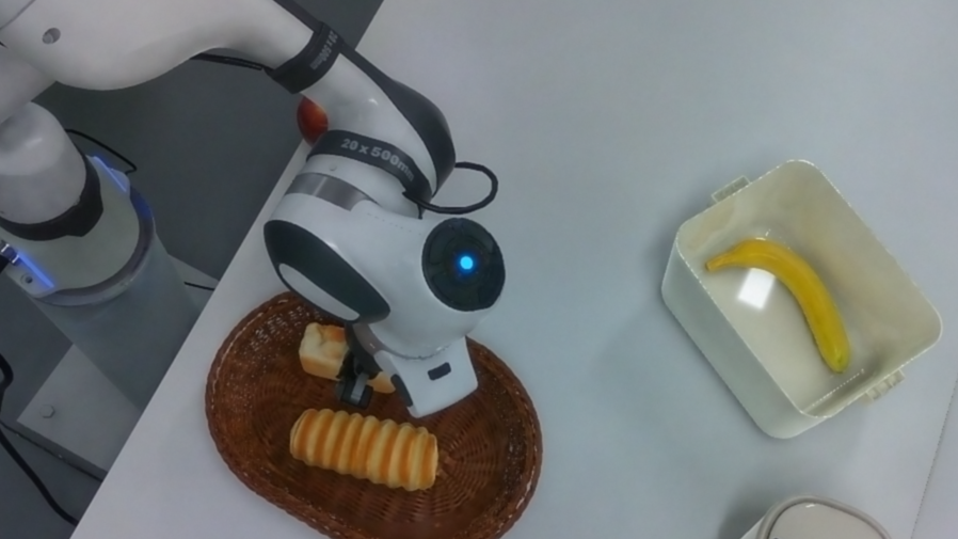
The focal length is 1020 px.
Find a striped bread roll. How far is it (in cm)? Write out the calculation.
Pixel: (323, 441)
Endpoints: (290, 433), (437, 462)
Size in the image = sqrt((437 - 290)^2 + (462 - 433)^2) = 150 px
True size ≈ 15.1 cm
Depth = focal length * true size / size in the image = 1020 * 15.1 / 150 = 102.7 cm
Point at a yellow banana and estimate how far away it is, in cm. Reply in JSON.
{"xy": [829, 335], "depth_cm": 112.1}
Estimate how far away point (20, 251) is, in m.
1.143
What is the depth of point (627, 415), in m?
1.108
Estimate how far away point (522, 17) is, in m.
1.266
